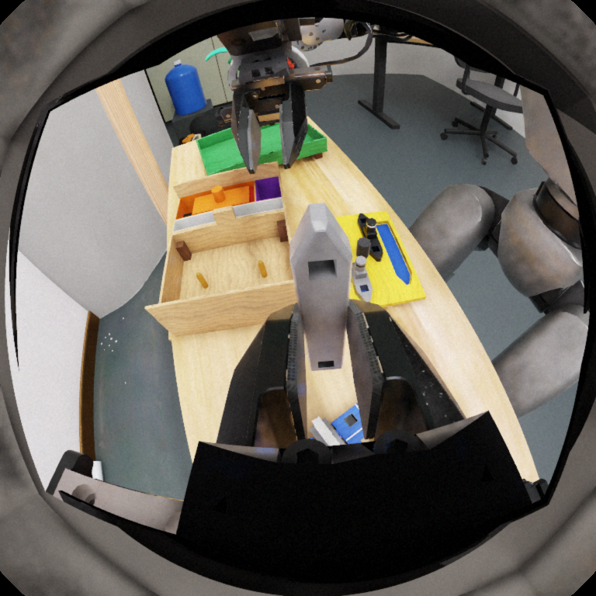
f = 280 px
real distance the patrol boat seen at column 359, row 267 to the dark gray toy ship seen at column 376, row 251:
42 millimetres
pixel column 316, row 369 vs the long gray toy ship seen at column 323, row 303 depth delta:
45 millimetres
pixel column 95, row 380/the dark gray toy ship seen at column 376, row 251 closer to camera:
the dark gray toy ship seen at column 376, row 251
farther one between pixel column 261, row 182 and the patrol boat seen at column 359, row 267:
pixel column 261, row 182
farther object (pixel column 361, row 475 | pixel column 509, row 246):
pixel column 509, row 246
